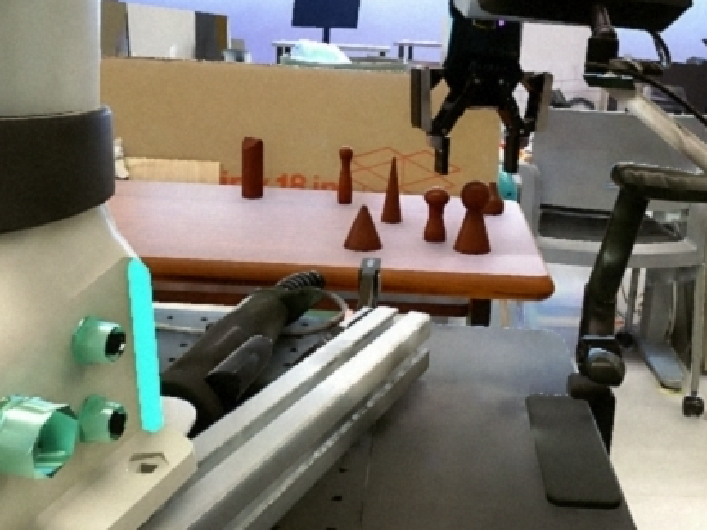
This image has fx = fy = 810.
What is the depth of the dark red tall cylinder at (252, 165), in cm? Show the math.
Real span: about 7.6 cm
Edges: (252, 137), (252, 199)
Span in pixels = 199 - 137 = 62 px
Distance = focal length * real span / span in pixels = 810 * 7.6 / 62 = 99.3 cm
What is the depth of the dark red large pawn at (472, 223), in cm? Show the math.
Real span: about 7.5 cm
Edges: (472, 180), (472, 255)
Span in pixels = 255 - 180 = 75 px
Distance = focal length * real span / span in pixels = 810 * 7.5 / 75 = 81.0 cm
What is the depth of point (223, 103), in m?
1.10
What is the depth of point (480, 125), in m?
1.10
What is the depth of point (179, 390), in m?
0.41
